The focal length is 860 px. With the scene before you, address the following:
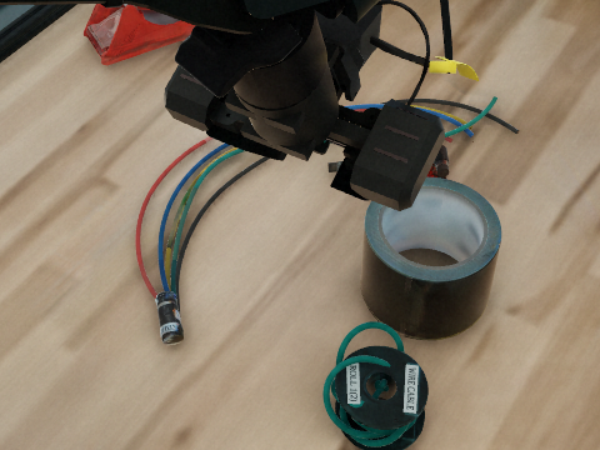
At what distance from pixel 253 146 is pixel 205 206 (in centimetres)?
18.7

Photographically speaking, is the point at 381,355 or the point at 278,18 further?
the point at 381,355

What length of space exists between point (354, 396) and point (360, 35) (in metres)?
0.250

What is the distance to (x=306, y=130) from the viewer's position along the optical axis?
520 mm

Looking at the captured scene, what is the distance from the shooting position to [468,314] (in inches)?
26.40

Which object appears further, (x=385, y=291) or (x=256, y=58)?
(x=385, y=291)

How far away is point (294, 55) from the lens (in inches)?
17.51

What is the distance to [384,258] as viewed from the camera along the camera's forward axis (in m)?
0.639

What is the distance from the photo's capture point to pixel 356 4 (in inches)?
18.18

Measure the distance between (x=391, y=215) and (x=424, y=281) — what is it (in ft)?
0.269

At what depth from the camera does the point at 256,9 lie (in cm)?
39.5

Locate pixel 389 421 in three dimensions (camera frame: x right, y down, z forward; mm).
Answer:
(61, 135, 594)

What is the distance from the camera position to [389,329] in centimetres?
63.3

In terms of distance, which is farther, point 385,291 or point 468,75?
point 385,291

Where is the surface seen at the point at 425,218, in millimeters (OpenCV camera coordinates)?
(103, -6, 712)

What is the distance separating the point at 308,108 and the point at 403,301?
213 millimetres

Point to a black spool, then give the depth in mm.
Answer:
(393, 414), 598 mm

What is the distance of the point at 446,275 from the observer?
0.629 m
